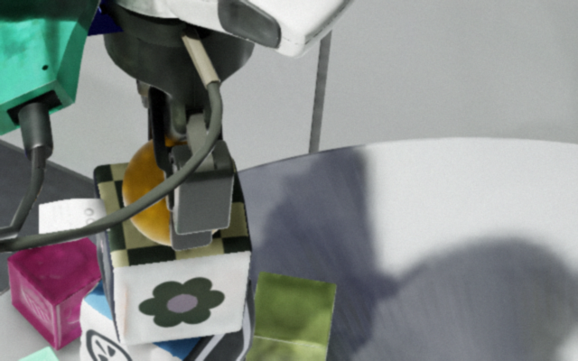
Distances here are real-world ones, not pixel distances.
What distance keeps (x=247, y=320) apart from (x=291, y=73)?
2.886 feet

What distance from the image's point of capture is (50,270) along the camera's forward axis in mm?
1202

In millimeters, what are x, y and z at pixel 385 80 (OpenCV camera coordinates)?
(103, -106, 1886)

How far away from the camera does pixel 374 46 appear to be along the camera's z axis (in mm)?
1858

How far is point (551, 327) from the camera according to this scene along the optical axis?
1.262m

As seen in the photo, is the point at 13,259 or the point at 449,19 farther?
the point at 449,19

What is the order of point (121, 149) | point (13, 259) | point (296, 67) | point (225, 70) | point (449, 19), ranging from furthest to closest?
point (121, 149) → point (296, 67) → point (449, 19) → point (13, 259) → point (225, 70)

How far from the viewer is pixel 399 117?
1.916m

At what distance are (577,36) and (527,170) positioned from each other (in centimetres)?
39.5

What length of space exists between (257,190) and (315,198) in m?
0.044

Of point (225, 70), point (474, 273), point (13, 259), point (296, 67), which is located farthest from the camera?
point (296, 67)

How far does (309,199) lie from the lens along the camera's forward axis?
1.324 meters

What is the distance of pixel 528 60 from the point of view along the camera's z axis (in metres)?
1.768

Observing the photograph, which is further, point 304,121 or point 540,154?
point 304,121

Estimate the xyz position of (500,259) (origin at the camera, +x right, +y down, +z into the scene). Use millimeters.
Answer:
(156, 58, 1298)

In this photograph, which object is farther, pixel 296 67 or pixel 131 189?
pixel 296 67

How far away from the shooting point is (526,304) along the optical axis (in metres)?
1.273

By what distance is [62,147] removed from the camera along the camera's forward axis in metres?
2.251

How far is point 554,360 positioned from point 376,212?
6.96 inches

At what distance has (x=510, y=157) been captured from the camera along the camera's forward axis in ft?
4.473

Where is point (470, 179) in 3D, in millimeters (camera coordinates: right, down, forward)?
(138, -1, 1347)

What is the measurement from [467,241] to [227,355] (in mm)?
287

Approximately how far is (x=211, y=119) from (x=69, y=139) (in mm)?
1472
